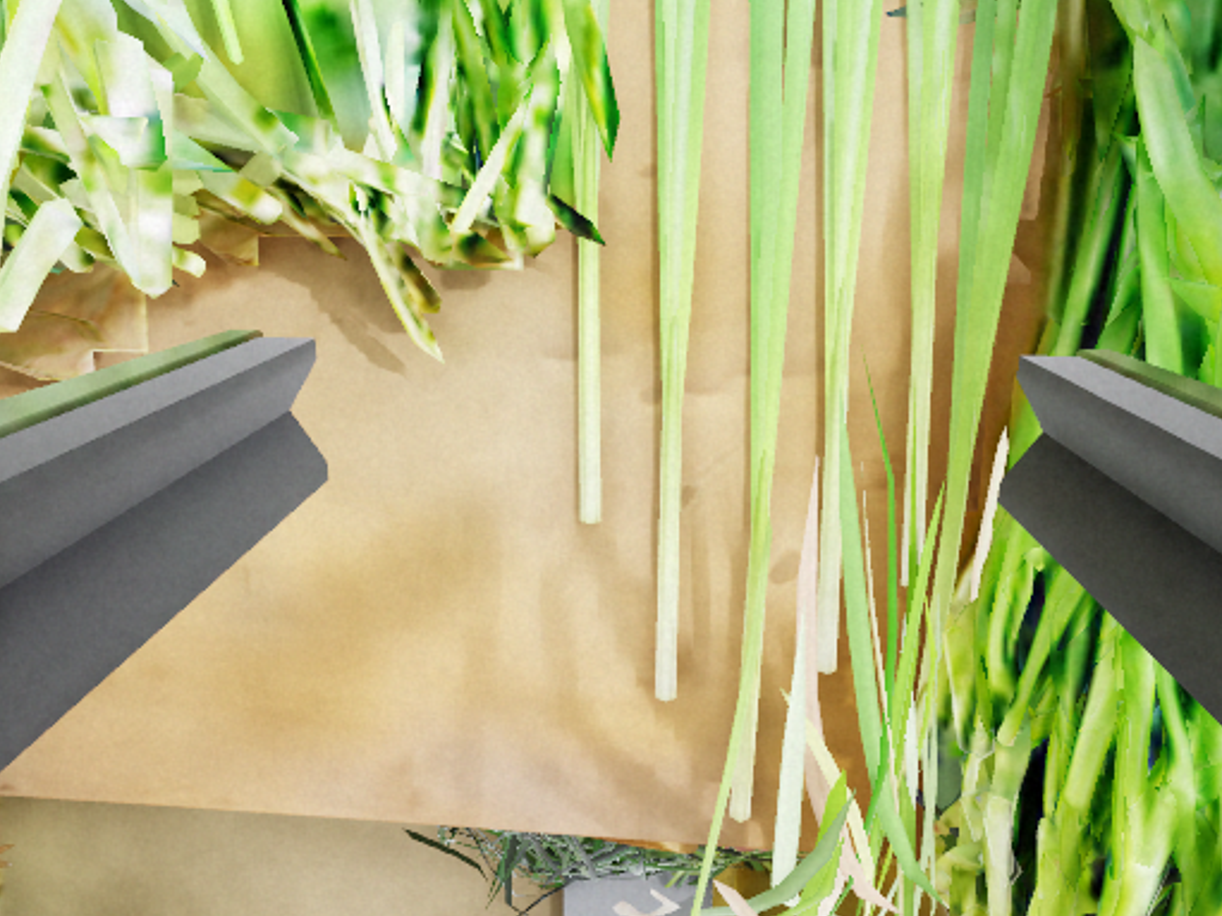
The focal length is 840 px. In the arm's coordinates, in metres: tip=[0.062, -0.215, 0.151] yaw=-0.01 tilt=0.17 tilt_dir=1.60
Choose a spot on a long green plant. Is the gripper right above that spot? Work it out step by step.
Long green plant: at (675, 106)
Going straight down, the gripper lands at: (665, 363)
Offset right in the picture ~ 0.001 m
Offset up in the picture ~ 0.065 m
Picture right, in the arm's axes = (cos(yaw), sin(yaw)) = (cos(-0.01), sin(-0.01)) = (1.000, -0.010)
Picture up, in the arm's axes = (-sin(yaw), cos(yaw)) = (0.010, 1.000)
Move = offset right * picture right + offset up * picture up = 0.001 * (1.000, -0.010) + 0.065 * (0.010, 1.000) = (0.002, 0.065) m
New position = tip + move = (0.062, -0.215) + (0.002, 0.065) = (0.064, -0.150) m
Distance to move = sqrt(0.002**2 + 0.065**2) = 0.065 m
Lined up (within 0.02 m)? 0.065 >= 0.02, so no
